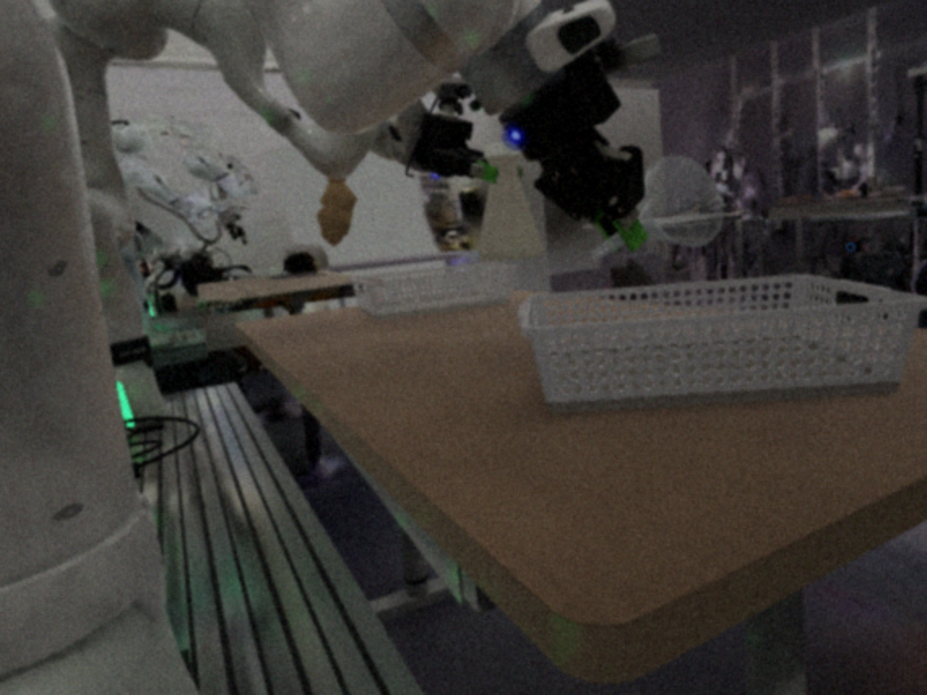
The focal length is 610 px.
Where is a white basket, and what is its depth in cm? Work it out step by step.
Location: (578, 367)
Opposite edges: (534, 352), (915, 330)
Span in the image = √((915 − 534)² + (352 − 330)²) = 382 px
True span ≈ 28.0 cm
Distance from the camera = focal length × true span / span in the image = 610 × 28.0 / 382 = 44.7 cm
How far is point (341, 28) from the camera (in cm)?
39.9
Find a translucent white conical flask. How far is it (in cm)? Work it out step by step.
Location: (513, 241)
Opposite edges: (510, 156), (510, 261)
Span in the image = 261 − 156 = 105 px
True span ≈ 15.4 cm
Distance from the camera = focal length × true span / span in the image = 610 × 15.4 / 105 = 89.5 cm
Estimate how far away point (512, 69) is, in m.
0.481
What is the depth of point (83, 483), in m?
0.267
